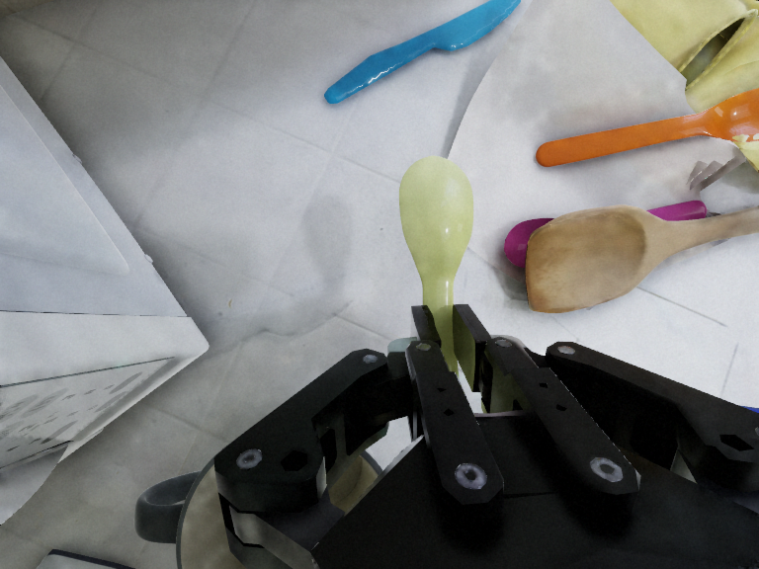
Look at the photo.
What distance is the blue plastic knife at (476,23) from the camera at, in millimeters? Just the number.
292
Break down the path from the hand to the wooden spoon at (613,247) into its three gripper-frame parts. (Unit: millimeters) Just the number. Positive means left and up and forward.
(-137, +13, +93)
To center the gripper on the blue plastic knife, go left or right?
right
